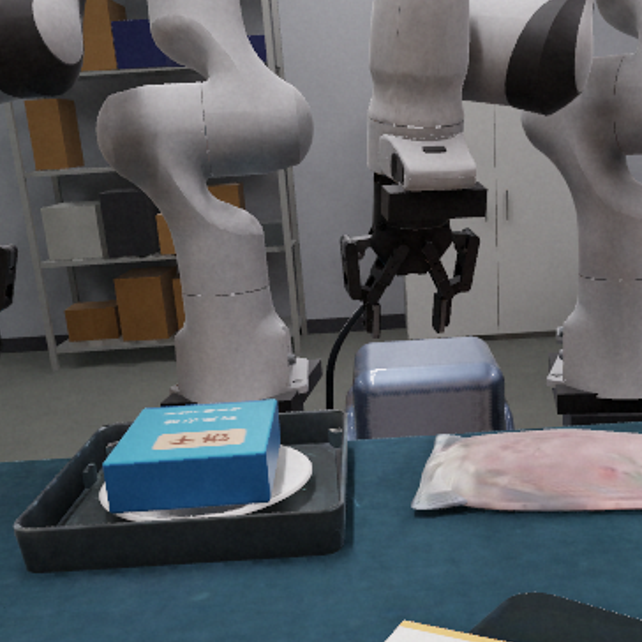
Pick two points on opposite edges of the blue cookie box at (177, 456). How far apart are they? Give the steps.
Actual size ≈ 16.1 cm
Edges: (104, 462), (278, 450)
Size in pixels = sqrt((278 - 104)^2 + (462 - 450)^2) = 174 px
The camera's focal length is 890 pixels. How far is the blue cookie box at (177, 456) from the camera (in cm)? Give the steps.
Distance from the camera = focal length * actual size / size in pixels = 890 * 16.1 / 174 = 82.4 cm
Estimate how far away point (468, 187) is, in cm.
77.0
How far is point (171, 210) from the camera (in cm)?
106.3
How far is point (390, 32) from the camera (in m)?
0.74
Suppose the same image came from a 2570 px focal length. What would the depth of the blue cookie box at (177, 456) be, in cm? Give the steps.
Distance from the camera = focal length * actual size / size in pixels = 2570 * 16.1 / 174 = 237.8 cm
